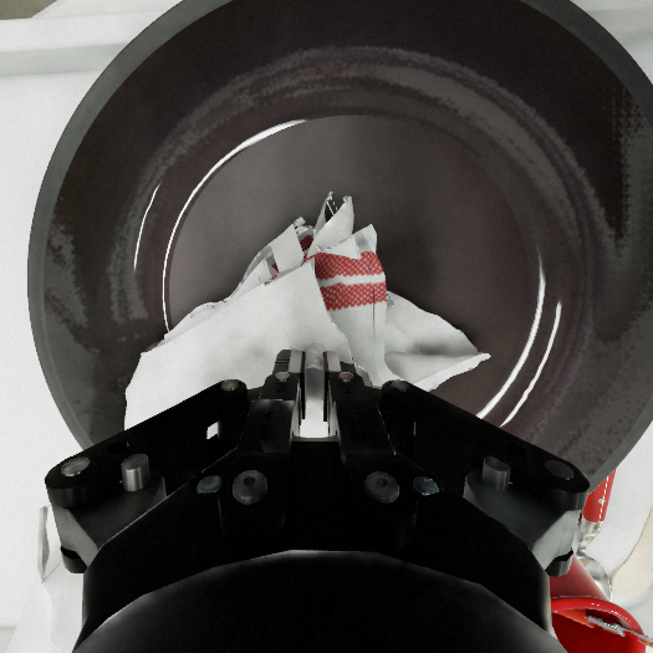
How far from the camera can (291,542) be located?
69mm

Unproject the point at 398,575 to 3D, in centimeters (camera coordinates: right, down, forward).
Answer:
(0.7, 2.5, 3.8)

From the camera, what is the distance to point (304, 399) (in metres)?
0.140

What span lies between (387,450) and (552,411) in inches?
7.46

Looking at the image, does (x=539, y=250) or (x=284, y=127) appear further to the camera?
(x=539, y=250)

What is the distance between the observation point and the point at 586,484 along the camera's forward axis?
0.276 feet

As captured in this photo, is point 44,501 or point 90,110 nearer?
point 90,110

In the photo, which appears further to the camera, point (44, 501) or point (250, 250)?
point (44, 501)

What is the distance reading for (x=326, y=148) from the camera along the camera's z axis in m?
0.184

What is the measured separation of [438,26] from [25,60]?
19.5 cm

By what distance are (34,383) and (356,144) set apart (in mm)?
262

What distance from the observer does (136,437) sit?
0.312 feet

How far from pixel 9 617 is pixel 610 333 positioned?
514 millimetres

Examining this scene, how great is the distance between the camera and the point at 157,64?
0.128 m

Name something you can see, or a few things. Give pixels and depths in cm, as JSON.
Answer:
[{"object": "wooden spoon", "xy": [626, 578], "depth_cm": 31.5}]

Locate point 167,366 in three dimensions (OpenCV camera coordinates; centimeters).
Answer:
(-8.4, 2.0, 18.2)

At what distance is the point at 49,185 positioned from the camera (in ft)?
0.450

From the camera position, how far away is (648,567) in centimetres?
31.1
